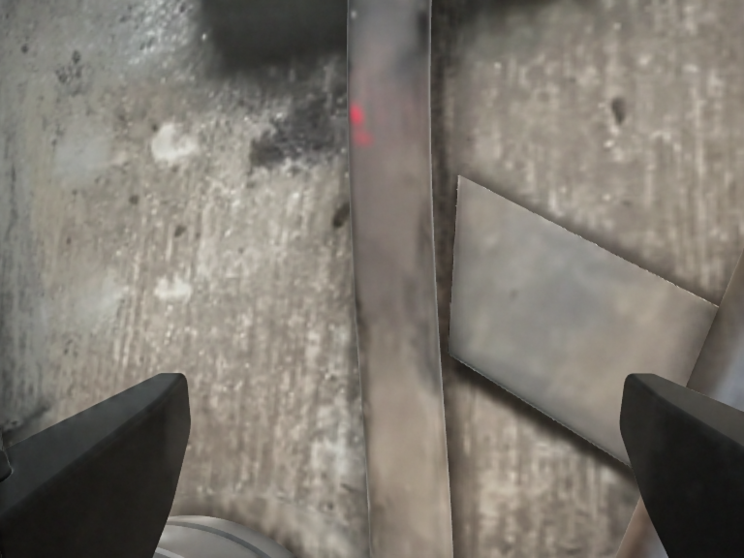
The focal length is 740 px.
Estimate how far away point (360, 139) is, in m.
0.309
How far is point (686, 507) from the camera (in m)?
0.098
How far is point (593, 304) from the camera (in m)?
0.298
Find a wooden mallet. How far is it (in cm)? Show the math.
Location: (400, 408)
Opposite edges: (353, 280), (435, 277)
Span in the image = sqrt((435 - 353)^2 + (280 - 277)^2) = 82 px
Actual span ≈ 3.4 cm
Distance from the camera = focal length * actual span / span in the image = 740 * 3.4 / 82 = 30.7 cm
